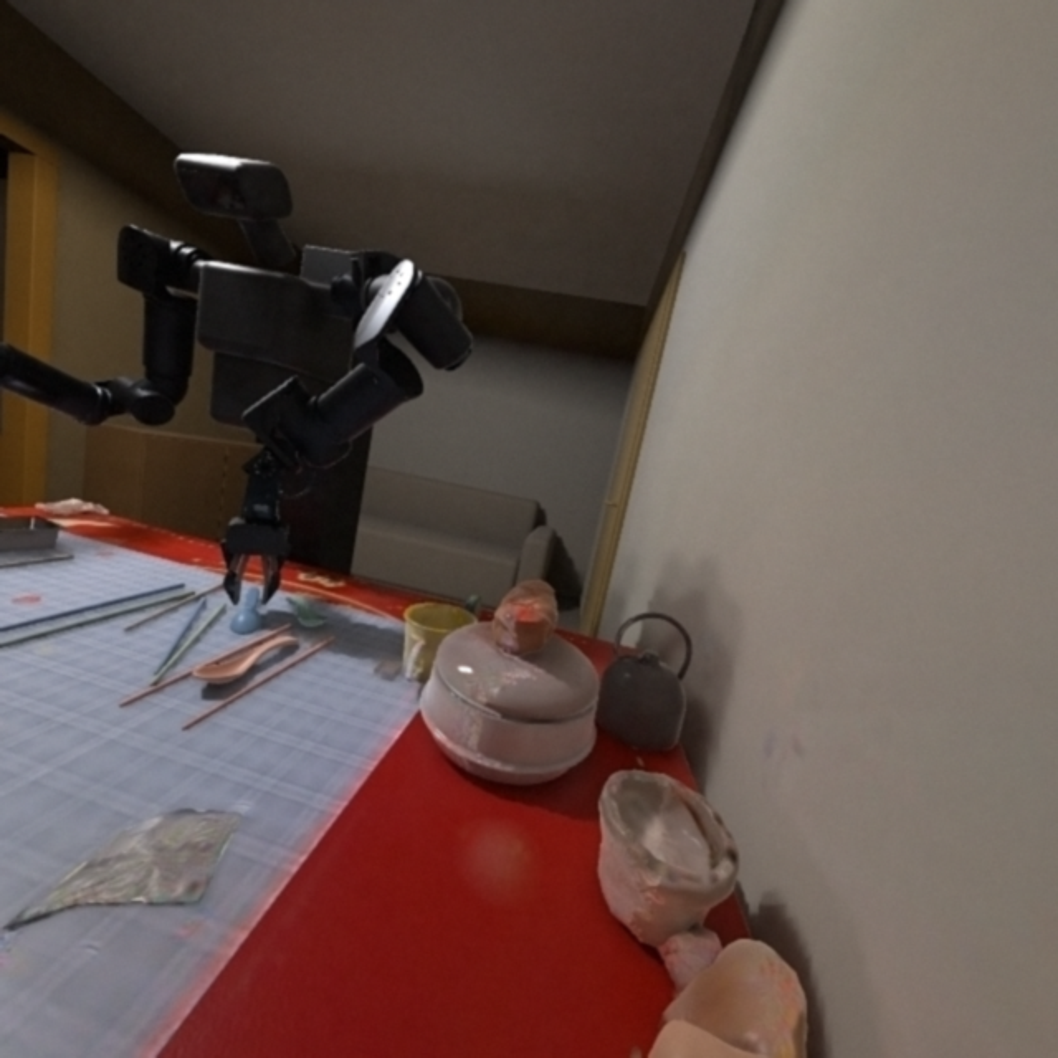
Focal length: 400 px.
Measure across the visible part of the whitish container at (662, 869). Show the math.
Real size ≈ 10.6 cm
Edge pixels: (611, 913), (722, 819)
Size in the image = sqrt((722 - 611)^2 + (913 - 819)^2) = 145 px
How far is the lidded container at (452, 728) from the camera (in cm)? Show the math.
Real size ≈ 19.2 cm
Edge pixels: (421, 710), (591, 748)
Size in the image = sqrt((591 - 421)^2 + (748 - 710)^2) = 174 px
Distance from the camera = focal length * real size / size in the image = 400 * 19.2 / 174 = 44.1 cm
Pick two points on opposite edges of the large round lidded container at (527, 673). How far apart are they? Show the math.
Real size ≈ 18.3 cm
Edge pixels: (436, 656), (598, 686)
Size in the image = sqrt((598 - 436)^2 + (686 - 656)^2) = 165 px
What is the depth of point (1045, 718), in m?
0.174
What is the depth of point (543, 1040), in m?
0.224
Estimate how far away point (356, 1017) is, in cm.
21.7
